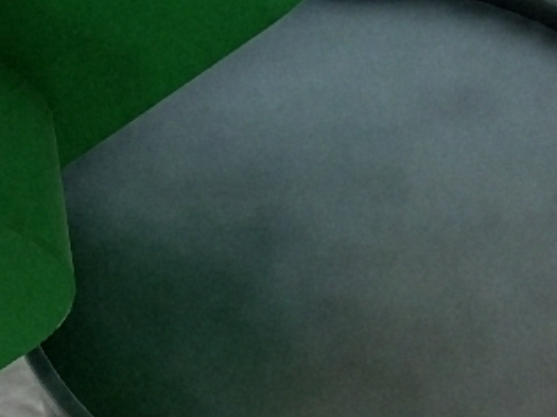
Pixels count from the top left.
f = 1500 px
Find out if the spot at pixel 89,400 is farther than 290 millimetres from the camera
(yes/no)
No
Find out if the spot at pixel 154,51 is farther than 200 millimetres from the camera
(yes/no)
No
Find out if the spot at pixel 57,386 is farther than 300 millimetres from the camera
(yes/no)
No
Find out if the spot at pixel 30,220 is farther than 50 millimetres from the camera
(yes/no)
Yes
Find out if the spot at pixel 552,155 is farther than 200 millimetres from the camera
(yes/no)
No
